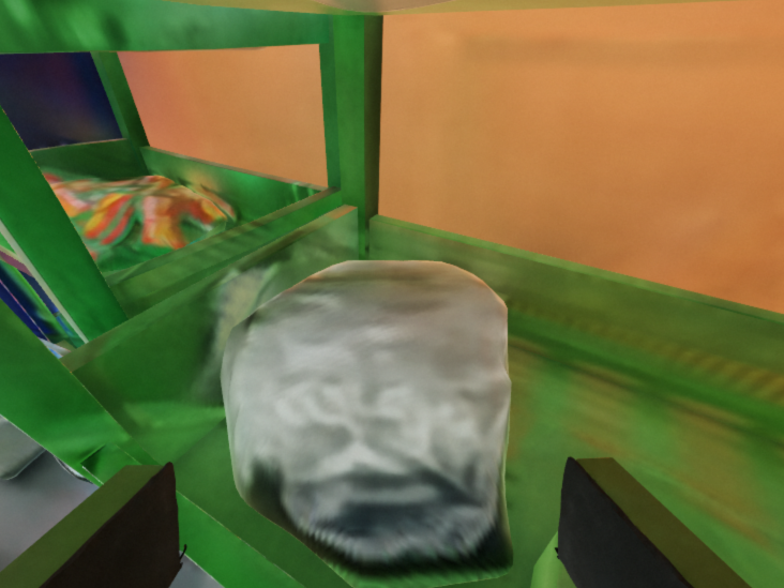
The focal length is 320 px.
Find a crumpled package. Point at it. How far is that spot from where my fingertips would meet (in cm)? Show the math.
Where the fingertips would meet: pixel (367, 486), depth ≈ 7.6 cm
Crumpled package: pixel (355, 351), depth ≈ 9.5 cm
Forward = object depth - fingertip depth = 9.5 - 7.6 = 1.9 cm
Right of the fingertips ≈ -0.3 cm
Down from the fingertips ≈ -3.0 cm
Distance = sqrt(forward^2 + right^2 + down^2) = sqrt(1.9^2 + (-0.3)^2 + (-3.0)^2) = 3.6 cm
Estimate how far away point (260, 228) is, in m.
0.177
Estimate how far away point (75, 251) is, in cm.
11.3
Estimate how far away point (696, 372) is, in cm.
14.5
